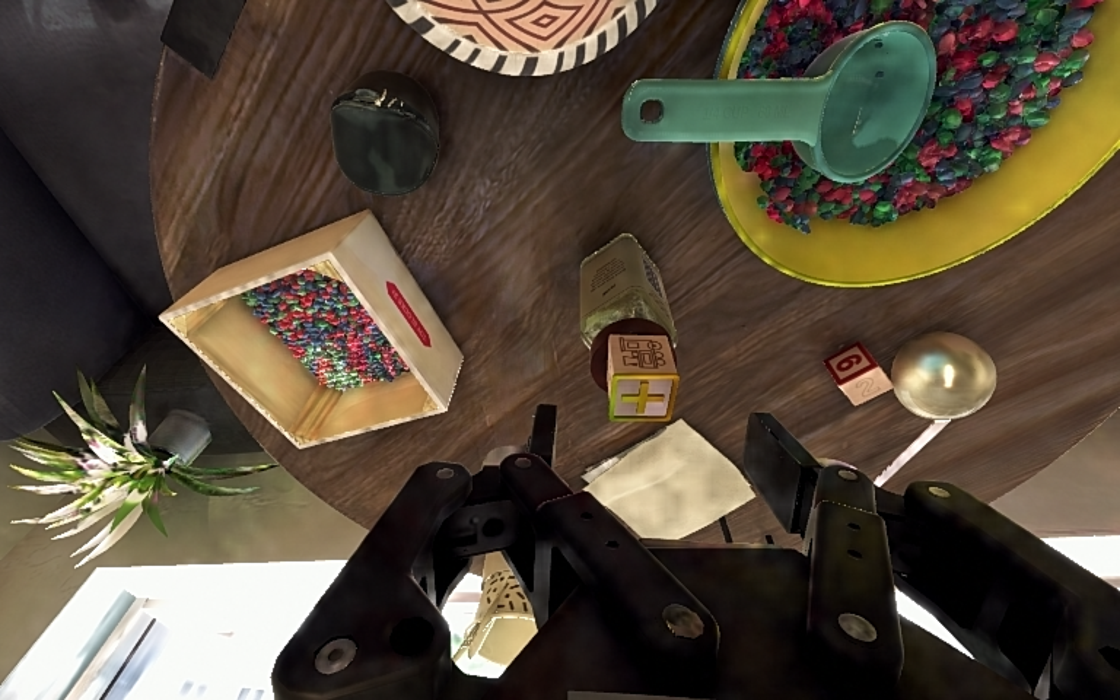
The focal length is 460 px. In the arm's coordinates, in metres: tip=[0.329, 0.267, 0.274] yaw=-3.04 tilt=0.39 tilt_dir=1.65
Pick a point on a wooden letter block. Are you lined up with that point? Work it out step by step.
Wooden letter block: pixel (643, 360)
Where the gripper would land: (616, 229)
Gap right in the picture ≈ 0.005 m
Gap up in the picture ≈ -0.007 m
Picture right, in the arm's axes = (cos(yaw), sin(yaw)) = (cos(-3.04), sin(-3.04)) = (-0.995, -0.101)
Picture up, in the arm's axes = (-sin(yaw), cos(yaw)) = (0.101, -0.995)
Move = gap right × picture right + gap up × picture up = 0.005 × (-0.995, -0.101) + (-0.007) × (0.101, -0.995) = (-0.006, 0.006) m
New position = tip + move = (0.329, 0.267) + (-0.006, 0.006) = (0.323, 0.273) m
Distance to move = √((-0.006)² + 0.006²) = 0.008 m
Lined up (within 0.02 m)? 0.008 < 0.02, so yes
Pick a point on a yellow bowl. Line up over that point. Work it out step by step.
Yellow bowl: pixel (1079, 111)
Where the gripper would land: (616, 229)
Gap right in the picture ≈ 0.190 m
Gap up in the picture ≈ 0.088 m
Picture right, in the arm's axes = (cos(yaw), sin(yaw)) = (cos(-3.04), sin(-3.04)) = (-0.995, -0.101)
Picture up, in the arm's axes = (-sin(yaw), cos(yaw)) = (0.101, -0.995)
Move = gap right × picture right + gap up × picture up = 0.190 × (-0.995, -0.101) + 0.088 × (0.101, -0.995) = (-0.180, -0.107) m
New position = tip + move = (0.329, 0.267) + (-0.180, -0.107) = (0.149, 0.160) m
Distance to move = √((-0.180)² + (-0.107)²) = 0.209 m
Lined up before moving (within 0.02 m)? 0.209 ≥ 0.02, so no
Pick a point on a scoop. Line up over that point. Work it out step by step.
Scoop: pixel (850, 120)
Where the gripper would land: (616, 229)
Gap right in the picture ≈ 0.107 m
Gap up in the picture ≈ 0.077 m
Picture right, in the arm's axes = (cos(yaw), sin(yaw)) = (cos(-3.04), sin(-3.04)) = (-0.995, -0.101)
Picture up, in the arm's axes = (-sin(yaw), cos(yaw)) = (0.101, -0.995)
Move = gap right × picture right + gap up × picture up = 0.107 × (-0.995, -0.101) + 0.077 × (0.101, -0.995) = (-0.099, -0.087) m
New position = tip + move = (0.329, 0.267) + (-0.099, -0.087) = (0.230, 0.180) m
Distance to move = √((-0.099)² + (-0.087)²) = 0.132 m
Lined up before moving (within 0.02 m)? 0.132 ≥ 0.02, so no
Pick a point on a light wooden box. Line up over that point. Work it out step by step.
Light wooden box: pixel (223, 324)
Where the gripper would land: (616, 229)
Gap right in the picture ≈ -0.268 m
Gap up in the picture ≈ -0.066 m
Picture right, in the arm's axes = (cos(yaw), sin(yaw)) = (cos(-3.04), sin(-3.04)) = (-0.995, -0.101)
Picture up, in the arm's axes = (-sin(yaw), cos(yaw)) = (0.101, -0.995)
Move = gap right × picture right + gap up × picture up = -0.268 × (-0.995, -0.101) + (-0.066) × (0.101, -0.995) = (0.260, 0.093) m
New position = tip + move = (0.329, 0.267) + (0.260, 0.093) = (0.589, 0.360) m
Distance to move = √(0.260² + 0.093²) = 0.276 m
Lined up before moving (within 0.02 m)? 0.276 ≥ 0.02, so no
